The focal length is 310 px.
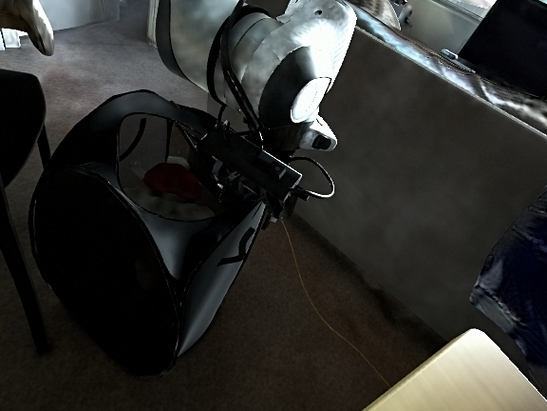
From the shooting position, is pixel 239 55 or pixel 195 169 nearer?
pixel 239 55

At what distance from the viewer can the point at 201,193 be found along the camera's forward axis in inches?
28.89

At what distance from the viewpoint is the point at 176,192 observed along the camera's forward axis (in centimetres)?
72.7

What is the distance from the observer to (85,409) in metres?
0.708

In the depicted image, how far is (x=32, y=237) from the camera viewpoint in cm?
62.2

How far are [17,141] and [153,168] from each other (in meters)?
0.250

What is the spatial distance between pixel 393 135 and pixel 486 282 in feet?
1.421

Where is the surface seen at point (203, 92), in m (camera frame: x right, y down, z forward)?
(-0.435, -0.701, 1.960)

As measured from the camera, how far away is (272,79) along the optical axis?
280 mm

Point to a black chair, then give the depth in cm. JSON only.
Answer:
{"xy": [17, 125], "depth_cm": 62.2}

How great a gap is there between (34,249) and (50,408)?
1.194ft

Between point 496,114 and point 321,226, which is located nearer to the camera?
point 496,114

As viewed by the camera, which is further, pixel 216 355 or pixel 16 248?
pixel 216 355

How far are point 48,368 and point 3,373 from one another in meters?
0.087

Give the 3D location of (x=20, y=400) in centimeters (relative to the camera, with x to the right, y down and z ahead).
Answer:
(-56.2, 43.2, 68.2)

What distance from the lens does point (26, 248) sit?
919mm

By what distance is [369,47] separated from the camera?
0.752 meters

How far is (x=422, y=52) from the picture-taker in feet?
2.485
